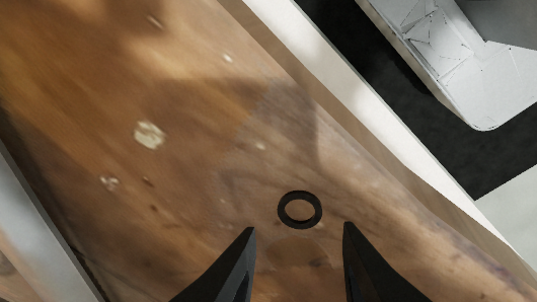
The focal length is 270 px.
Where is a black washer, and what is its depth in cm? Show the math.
Location: (284, 200)
Edge pixels: (277, 210), (322, 210)
Apparent span = 322 - 277 = 45 px
Real span: about 1.9 cm
Depth = focal length * real span / apparent span = 270 * 1.9 / 45 = 11.4 cm
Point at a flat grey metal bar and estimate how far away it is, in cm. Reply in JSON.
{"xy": [56, 277], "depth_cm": 14.0}
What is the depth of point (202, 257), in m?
0.137
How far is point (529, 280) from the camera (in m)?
0.137
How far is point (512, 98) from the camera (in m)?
0.614
